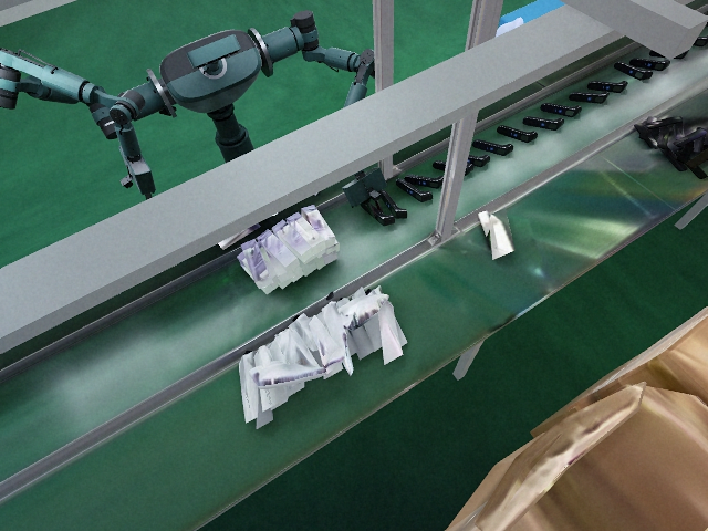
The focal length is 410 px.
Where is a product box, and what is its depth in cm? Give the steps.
Location: (264, 238)
Opposite edges: (261, 234), (295, 268)
Apparent size = sqrt((295 - 261)**2 + (268 - 234)**2) = 48 px
Real size ~ 16.5 cm
Distance from the camera = focal length * real size / apparent size = 410 * 16.5 / 48 = 140.9 cm
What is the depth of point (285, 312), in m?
1.350
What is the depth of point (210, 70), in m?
1.358
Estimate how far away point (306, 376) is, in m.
1.142
